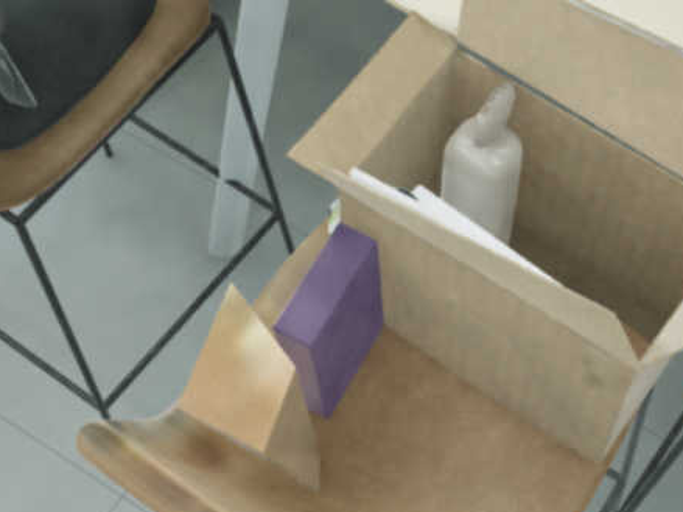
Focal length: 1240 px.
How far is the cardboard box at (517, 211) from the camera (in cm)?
132.0
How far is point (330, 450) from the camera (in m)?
1.361
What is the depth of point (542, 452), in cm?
135.1
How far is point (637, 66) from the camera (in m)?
1.165
